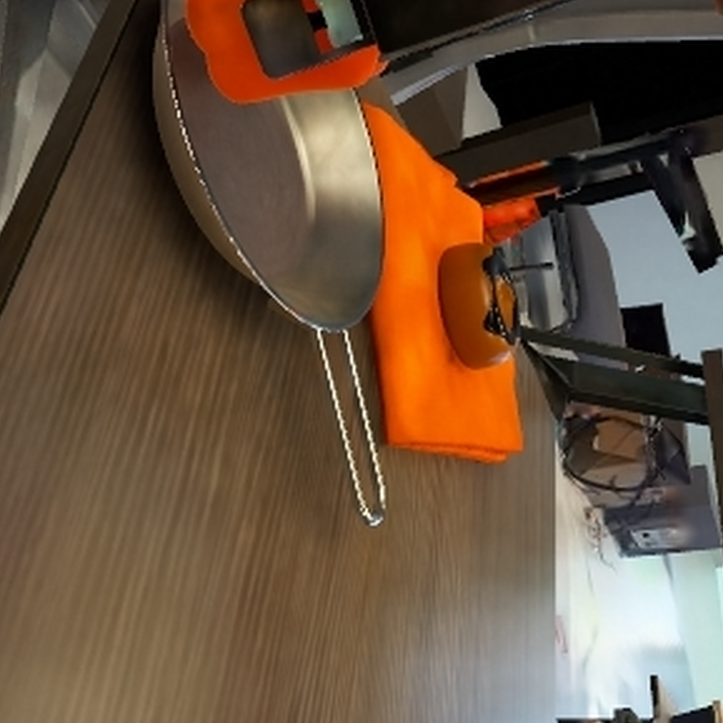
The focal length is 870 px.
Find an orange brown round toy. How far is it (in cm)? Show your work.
Pixel: (481, 311)
Opposite edges: (466, 243), (491, 367)
Span in the image = √((491 − 466)² + (367 − 243)²) = 126 px
True span ≈ 6.1 cm
Distance = focal length × true span ÷ span in the image = 870 × 6.1 ÷ 126 = 42.1 cm
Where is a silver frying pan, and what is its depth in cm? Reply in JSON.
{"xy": [316, 181], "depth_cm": 34.9}
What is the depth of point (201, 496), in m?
0.259
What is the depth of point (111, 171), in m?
0.244
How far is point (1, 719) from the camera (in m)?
0.185
